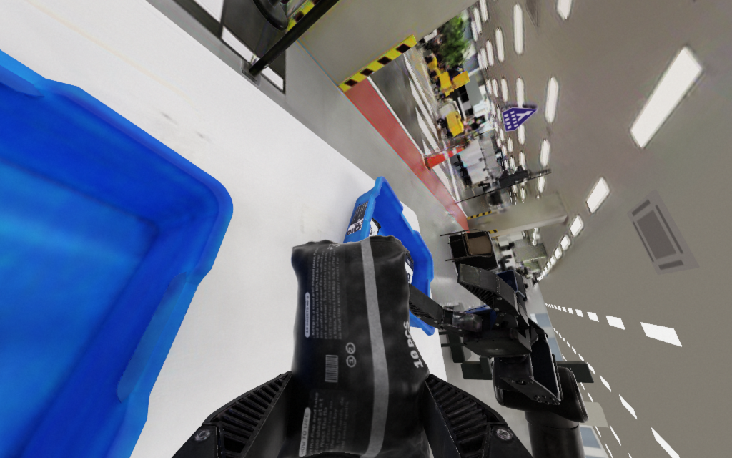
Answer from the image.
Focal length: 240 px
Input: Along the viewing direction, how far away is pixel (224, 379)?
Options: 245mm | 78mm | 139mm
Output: 245mm
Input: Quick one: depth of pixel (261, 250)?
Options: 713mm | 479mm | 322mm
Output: 322mm
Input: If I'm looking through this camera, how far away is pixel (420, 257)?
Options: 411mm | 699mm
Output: 699mm
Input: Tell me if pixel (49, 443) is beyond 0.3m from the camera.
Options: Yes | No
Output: No
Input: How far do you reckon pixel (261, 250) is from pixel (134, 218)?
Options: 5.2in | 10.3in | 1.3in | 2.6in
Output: 5.2in
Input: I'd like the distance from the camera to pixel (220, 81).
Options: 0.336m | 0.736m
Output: 0.336m
